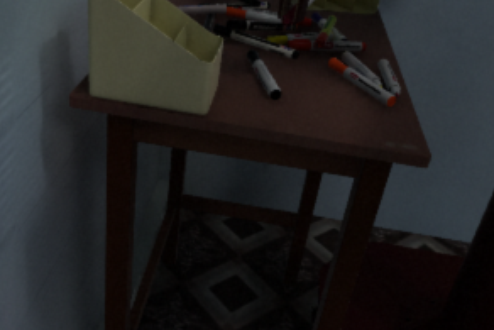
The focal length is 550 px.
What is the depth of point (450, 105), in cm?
150.9
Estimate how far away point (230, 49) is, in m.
0.84
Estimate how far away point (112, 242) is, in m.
0.80
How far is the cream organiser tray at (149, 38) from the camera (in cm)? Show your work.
Physical size ≈ 15.3 cm
Edges: (88, 31), (221, 53)
Size in the image = √((221 − 88)² + (53 − 31)²) = 135 px
Distance from the camera = focal length × physical size / size in the image = 550 × 15.3 / 135 = 62.3 cm
